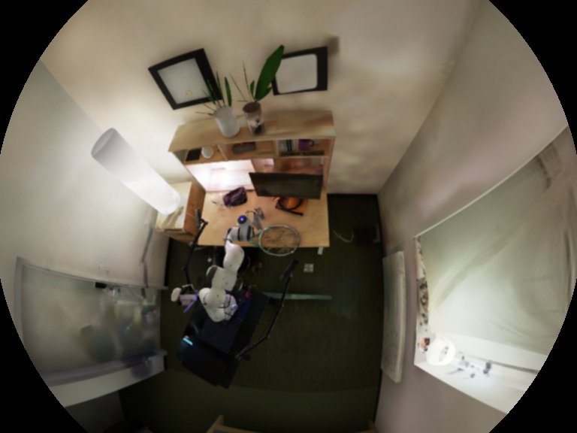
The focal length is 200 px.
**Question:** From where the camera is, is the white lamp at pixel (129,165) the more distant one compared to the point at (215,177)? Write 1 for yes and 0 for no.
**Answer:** 0

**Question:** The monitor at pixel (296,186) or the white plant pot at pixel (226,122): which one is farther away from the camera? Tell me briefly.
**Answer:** That would be the monitor.

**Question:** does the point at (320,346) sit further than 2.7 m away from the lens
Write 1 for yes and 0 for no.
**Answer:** 0

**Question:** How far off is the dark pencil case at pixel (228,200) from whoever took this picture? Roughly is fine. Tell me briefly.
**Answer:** It's roughly 1.9 m from the lens.

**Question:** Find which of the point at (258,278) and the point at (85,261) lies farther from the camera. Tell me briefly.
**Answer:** The point at (258,278) is further away.

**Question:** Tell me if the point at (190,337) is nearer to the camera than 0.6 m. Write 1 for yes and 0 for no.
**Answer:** 0

